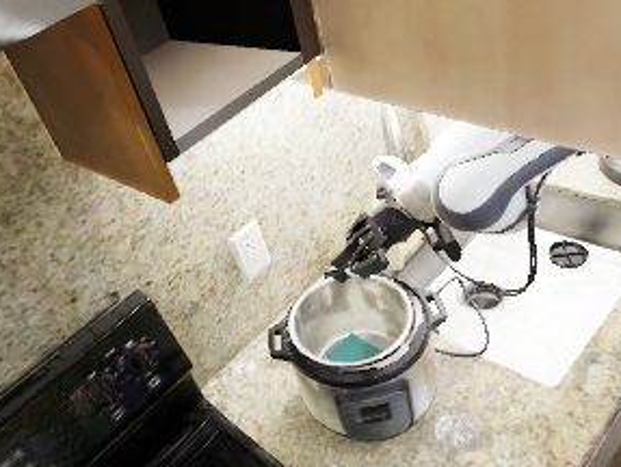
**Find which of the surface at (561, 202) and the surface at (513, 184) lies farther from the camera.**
the surface at (561, 202)

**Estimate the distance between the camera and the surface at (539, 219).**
1.52 m

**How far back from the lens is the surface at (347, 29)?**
0.67 m

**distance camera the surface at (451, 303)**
1.42 m

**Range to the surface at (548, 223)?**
1.51 m

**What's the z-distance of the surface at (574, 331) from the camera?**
1.29 m

